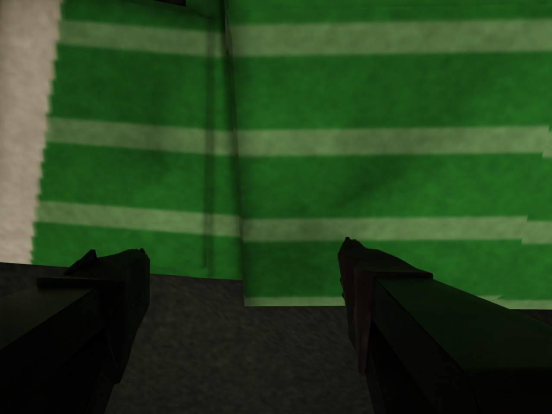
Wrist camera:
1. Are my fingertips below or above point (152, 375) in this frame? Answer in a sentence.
The fingertips appear above point (152, 375) in the frame.
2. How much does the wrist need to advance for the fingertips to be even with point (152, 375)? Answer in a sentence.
The fingertips would come level with point (152, 375) after a forward move of 4.2 centimeters.
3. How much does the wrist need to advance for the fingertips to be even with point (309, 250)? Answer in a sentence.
The fingertips would come level with point (309, 250) after a forward move of 2.2 centimeters.
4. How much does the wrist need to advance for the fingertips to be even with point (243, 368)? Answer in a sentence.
The fingertips would come level with point (243, 368) after a forward move of 4.1 centimeters.
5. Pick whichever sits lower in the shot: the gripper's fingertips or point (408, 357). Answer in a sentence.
Point (408, 357) is lower in the shot.
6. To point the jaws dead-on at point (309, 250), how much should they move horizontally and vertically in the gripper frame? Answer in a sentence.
To center point (309, 250) on the tool axis, the gripper moves 1.7 centimeters right and 1.1 centimeters down.
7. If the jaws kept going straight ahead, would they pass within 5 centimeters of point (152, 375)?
No.
